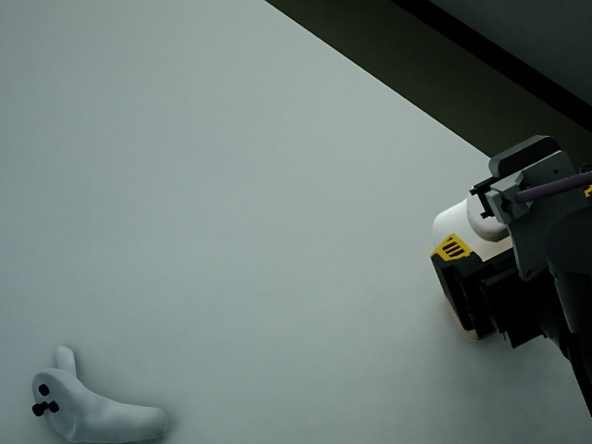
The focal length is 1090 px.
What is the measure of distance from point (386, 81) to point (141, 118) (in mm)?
880

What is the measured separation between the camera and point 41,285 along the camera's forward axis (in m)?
1.056

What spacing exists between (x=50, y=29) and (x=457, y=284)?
62.6cm

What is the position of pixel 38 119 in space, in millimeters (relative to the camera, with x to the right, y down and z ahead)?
(-267, -106, 1129)

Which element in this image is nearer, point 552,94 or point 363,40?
point 552,94

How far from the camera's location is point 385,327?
3.231 feet

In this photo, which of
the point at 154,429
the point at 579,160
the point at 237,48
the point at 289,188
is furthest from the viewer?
the point at 579,160

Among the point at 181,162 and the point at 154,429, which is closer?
the point at 154,429

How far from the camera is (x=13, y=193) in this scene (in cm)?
110.0

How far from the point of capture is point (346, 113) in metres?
1.074

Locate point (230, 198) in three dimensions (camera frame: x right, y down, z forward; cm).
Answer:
(-6.3, -2.3, 105.9)

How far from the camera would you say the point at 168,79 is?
1.122 meters

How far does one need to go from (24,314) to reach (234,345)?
21.1cm

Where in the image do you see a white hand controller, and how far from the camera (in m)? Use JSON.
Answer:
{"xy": [89, 425], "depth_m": 0.954}

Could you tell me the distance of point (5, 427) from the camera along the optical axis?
100.7 cm

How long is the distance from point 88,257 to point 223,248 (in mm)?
134

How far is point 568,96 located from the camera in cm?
178.5

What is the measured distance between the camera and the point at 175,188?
1073 mm
